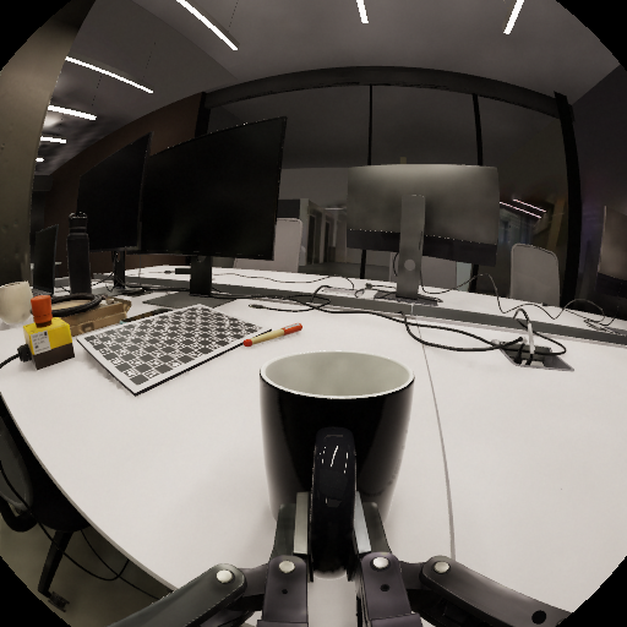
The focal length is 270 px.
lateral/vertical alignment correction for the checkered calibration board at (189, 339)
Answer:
The alignment correction needed for the checkered calibration board at (189, 339) in the end effector's frame is 20.4cm left and 2.2cm up.
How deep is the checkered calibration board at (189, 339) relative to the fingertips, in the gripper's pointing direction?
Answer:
The forward distance from the fingertips along the tool axis to the checkered calibration board at (189, 339) is 30.5cm.
